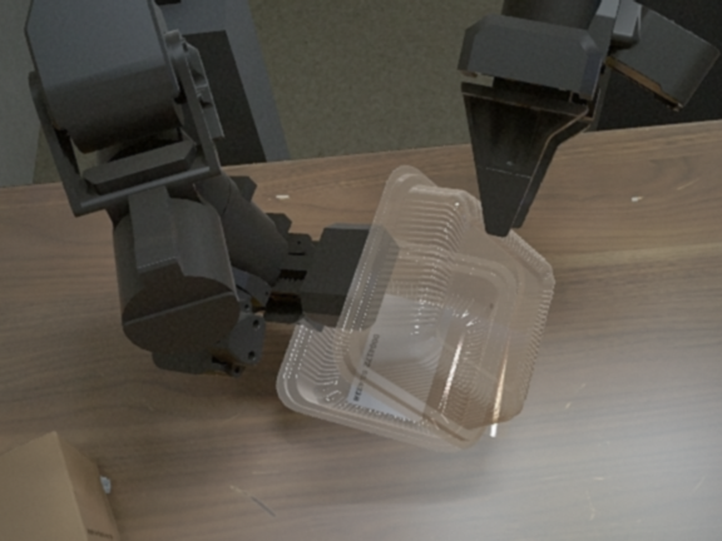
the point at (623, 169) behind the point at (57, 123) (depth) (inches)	11.2
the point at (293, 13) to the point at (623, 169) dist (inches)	54.3
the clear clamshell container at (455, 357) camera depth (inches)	19.7
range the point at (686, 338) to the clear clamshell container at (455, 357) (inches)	9.2
